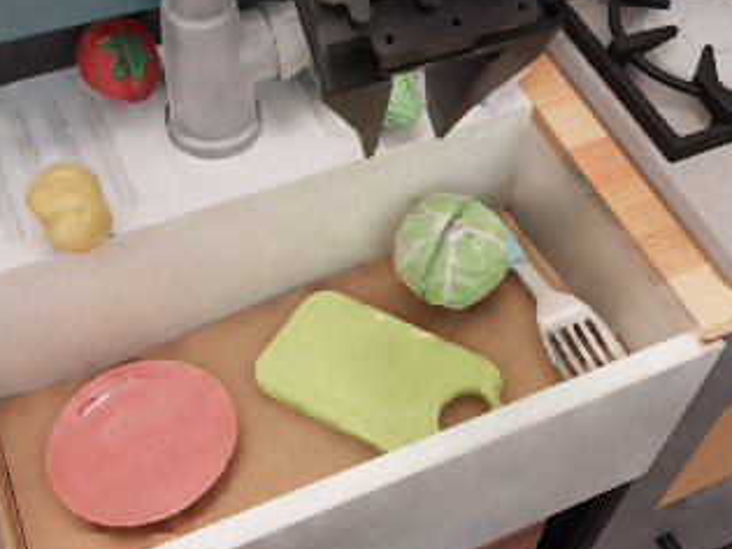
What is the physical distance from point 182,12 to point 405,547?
0.272m

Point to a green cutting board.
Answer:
(372, 352)

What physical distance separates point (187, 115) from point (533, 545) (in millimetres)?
398

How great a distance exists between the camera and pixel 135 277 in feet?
1.612

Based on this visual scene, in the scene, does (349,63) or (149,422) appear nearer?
(349,63)

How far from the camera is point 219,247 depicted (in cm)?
50.1

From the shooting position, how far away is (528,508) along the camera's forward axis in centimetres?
51.5

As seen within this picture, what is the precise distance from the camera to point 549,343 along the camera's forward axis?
20.04 inches

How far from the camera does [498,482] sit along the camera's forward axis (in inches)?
18.15

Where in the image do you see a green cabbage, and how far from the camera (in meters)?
(461, 261), 0.499 meters

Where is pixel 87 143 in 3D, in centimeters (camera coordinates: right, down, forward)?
(-13.9, -6.5, 49.5)

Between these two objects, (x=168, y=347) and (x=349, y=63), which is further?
(x=168, y=347)

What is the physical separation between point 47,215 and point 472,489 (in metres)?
0.228

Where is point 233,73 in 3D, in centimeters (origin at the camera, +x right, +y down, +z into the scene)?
(-6.1, -9.3, 46.1)

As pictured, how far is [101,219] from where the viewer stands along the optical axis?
438 mm

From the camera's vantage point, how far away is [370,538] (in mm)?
445

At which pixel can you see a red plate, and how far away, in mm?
(126,429), 500 mm

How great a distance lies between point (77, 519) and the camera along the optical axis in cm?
47.4

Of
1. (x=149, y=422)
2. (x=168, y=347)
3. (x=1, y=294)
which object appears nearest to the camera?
(x=1, y=294)

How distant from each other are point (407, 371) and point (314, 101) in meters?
0.149
